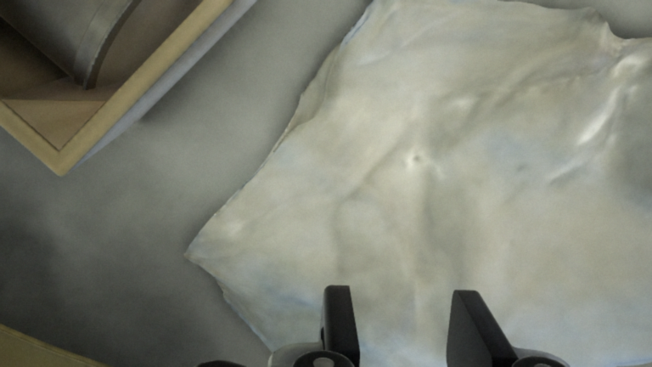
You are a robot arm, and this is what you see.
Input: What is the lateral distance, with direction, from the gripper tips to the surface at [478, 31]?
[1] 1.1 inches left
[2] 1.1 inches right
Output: 2
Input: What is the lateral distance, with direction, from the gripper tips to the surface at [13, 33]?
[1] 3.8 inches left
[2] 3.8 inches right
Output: 1
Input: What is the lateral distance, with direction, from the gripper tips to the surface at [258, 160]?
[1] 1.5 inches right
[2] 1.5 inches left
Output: 2
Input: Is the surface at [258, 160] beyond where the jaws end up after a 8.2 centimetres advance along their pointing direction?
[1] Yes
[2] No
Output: 2
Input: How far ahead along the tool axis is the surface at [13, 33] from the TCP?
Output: 0.5 inches.
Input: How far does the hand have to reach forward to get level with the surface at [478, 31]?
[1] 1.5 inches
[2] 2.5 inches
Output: 1
